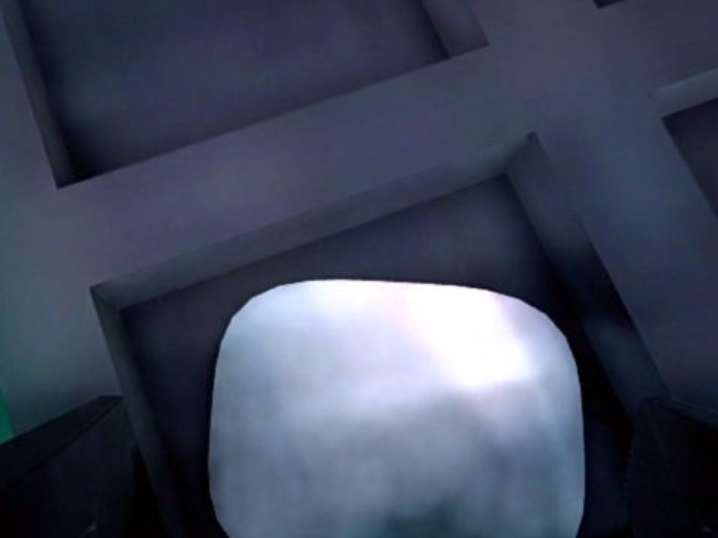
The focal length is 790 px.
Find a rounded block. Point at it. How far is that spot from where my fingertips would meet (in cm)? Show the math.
Where the fingertips would meet: at (380, 446), depth ≈ 9.0 cm
Rounded block: at (334, 398), depth ≈ 10.8 cm
Ahead = object depth - fingertip depth = 10.8 - 9.0 = 1.8 cm
Right of the fingertips ≈ -0.4 cm
Down from the fingertips ≈ -0.2 cm
Straight-line distance = √(ahead² + right² + down²) = √(1.8² + (-0.4)² + (-0.2)²) = 1.9 cm
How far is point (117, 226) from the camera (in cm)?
10.1
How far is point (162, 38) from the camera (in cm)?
12.8
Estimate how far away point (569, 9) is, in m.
0.111
